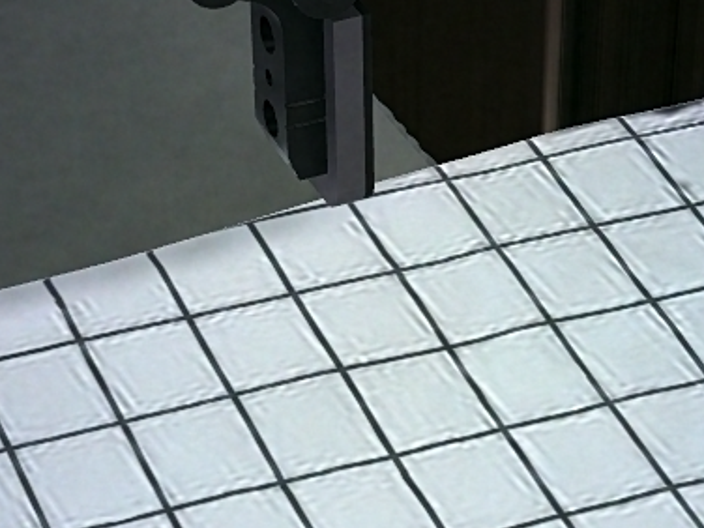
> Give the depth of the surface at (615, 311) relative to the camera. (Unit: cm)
About 104.5 centimeters.
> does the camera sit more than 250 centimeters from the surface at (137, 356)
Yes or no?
No.
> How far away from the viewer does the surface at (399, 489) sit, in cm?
About 97.0 centimeters.
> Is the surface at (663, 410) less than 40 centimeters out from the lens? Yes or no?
No.
